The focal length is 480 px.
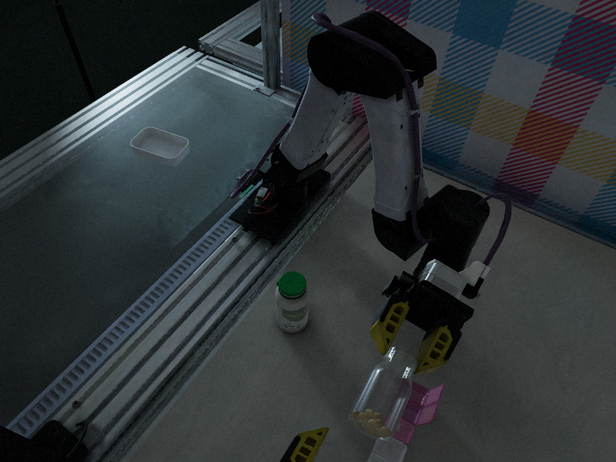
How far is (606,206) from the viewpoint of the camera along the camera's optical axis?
909 mm

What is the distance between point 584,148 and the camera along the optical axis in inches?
33.83

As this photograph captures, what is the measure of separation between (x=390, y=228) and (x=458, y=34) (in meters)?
0.421

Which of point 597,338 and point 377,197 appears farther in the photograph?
point 597,338

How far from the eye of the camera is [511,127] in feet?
2.987

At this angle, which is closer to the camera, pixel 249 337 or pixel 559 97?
pixel 249 337

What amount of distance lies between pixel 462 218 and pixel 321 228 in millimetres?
355

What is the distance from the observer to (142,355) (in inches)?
28.31

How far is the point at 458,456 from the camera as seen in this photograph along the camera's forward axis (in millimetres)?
641

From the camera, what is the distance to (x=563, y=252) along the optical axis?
866mm

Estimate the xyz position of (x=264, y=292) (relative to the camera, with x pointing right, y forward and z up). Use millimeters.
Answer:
(-74, 819, -104)

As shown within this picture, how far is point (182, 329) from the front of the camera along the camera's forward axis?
29.45 inches

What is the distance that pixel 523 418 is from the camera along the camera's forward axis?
0.675 metres

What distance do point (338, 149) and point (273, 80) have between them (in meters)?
0.250

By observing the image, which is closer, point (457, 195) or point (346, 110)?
point (457, 195)

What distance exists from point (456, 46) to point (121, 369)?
781 mm

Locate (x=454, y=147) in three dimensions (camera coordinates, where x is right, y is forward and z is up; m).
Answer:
(0.309, 1.012, 0.177)
